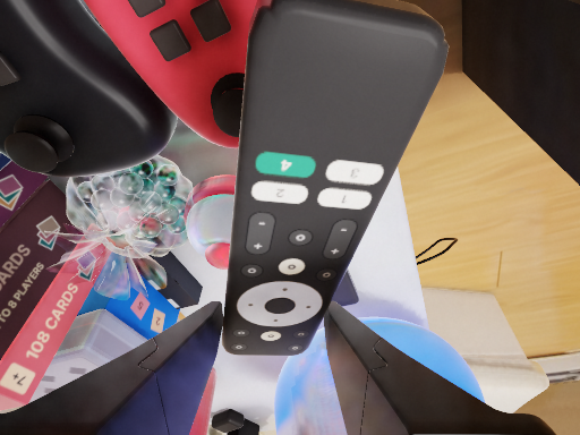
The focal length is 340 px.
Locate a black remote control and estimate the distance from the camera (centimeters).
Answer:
(368, 67), 6.1 centimeters

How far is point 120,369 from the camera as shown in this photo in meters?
0.079

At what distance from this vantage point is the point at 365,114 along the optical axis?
67 millimetres

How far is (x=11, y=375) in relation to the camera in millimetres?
171

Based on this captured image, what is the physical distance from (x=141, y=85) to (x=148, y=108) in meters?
0.010

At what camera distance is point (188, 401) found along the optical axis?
3.92 inches

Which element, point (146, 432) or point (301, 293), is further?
point (301, 293)

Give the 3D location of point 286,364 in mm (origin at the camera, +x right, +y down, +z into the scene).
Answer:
(-3, 128, 294)

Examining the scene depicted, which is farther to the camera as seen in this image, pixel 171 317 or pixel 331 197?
pixel 171 317

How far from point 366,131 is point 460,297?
94.4 cm

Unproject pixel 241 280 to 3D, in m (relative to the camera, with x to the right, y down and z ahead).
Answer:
(-0.015, 0.019, 0.104)

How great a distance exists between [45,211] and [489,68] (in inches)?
19.12

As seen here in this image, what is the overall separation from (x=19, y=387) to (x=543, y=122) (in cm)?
45.8

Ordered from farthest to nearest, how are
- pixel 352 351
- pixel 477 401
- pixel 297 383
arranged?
pixel 297 383 → pixel 352 351 → pixel 477 401

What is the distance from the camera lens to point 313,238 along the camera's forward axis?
9.2 centimetres

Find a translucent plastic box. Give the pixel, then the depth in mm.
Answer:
(119,337), 216 mm

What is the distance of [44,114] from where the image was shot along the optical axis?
149 millimetres

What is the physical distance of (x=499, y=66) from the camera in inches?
15.54

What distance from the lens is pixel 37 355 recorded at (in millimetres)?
185
